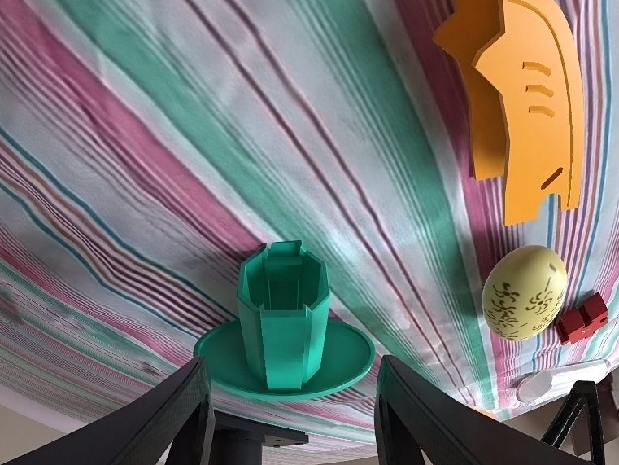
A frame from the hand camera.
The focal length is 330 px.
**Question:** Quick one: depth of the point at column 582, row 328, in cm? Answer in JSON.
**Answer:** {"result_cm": 17.3}

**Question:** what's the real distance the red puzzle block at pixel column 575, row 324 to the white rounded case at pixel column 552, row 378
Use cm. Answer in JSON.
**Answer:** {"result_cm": 14.0}

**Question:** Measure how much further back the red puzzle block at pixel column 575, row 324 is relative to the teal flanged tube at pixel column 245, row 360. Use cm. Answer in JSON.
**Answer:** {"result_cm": 4.0}

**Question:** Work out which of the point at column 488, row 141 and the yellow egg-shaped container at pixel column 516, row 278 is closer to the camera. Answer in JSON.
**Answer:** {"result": "point at column 488, row 141"}

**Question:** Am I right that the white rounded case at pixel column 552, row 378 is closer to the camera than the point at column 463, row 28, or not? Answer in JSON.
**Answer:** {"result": false}

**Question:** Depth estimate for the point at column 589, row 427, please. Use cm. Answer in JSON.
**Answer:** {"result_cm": 12.0}

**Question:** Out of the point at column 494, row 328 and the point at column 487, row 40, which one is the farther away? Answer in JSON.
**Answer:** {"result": "point at column 494, row 328"}

